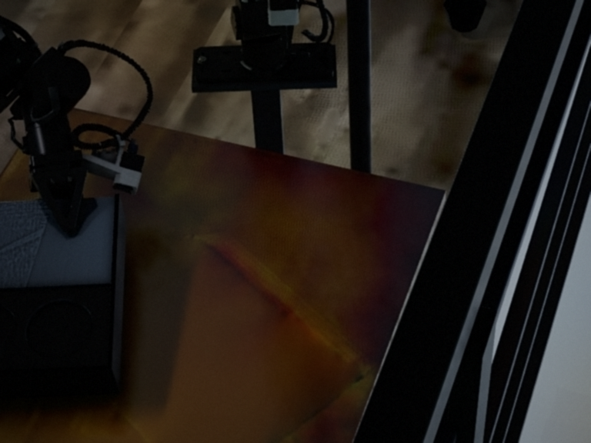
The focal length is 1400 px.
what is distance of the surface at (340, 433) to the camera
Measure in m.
1.62 metres
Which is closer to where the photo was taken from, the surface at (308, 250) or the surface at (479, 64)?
the surface at (308, 250)
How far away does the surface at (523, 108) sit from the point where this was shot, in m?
1.57 metres
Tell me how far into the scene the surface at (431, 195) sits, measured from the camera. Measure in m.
1.86 metres
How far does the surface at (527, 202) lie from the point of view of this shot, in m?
1.78 metres
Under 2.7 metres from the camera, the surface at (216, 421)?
yep
